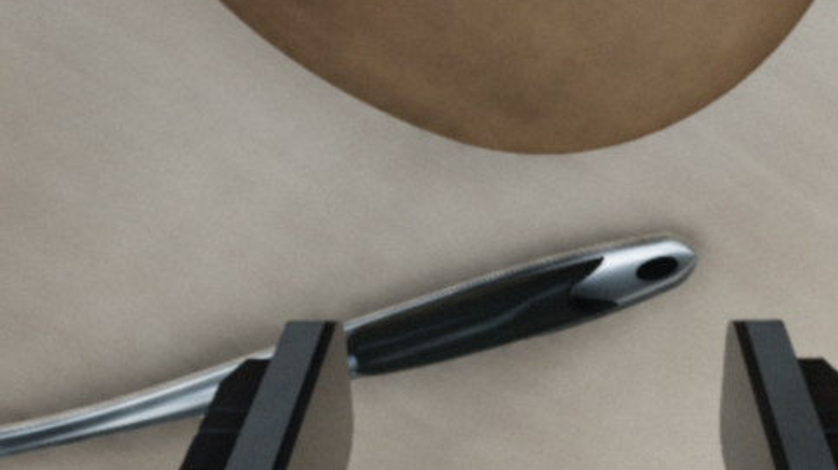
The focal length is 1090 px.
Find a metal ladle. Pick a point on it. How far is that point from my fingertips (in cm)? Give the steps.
Where the fingertips would meet: pixel (535, 390), depth ≈ 14.8 cm
Metal ladle: pixel (481, 326), depth ≈ 27.6 cm
Ahead = object depth - fingertip depth = 27.6 - 14.8 = 12.8 cm
Right of the fingertips ≈ -1.6 cm
Down from the fingertips ≈ 0.8 cm
Straight-line distance = √(ahead² + right² + down²) = √(12.8² + (-1.6)² + 0.8²) = 12.9 cm
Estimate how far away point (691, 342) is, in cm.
29.7
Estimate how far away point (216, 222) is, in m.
0.288
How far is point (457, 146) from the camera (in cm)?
28.2
